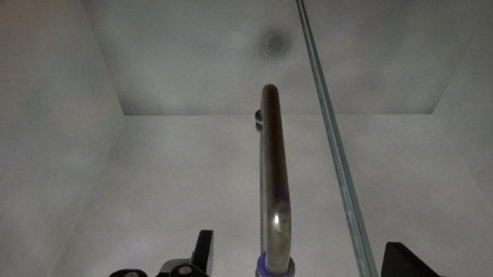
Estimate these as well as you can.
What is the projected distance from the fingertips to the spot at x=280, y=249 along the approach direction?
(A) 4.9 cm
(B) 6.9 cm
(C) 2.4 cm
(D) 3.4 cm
A
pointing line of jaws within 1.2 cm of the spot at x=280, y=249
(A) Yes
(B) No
B
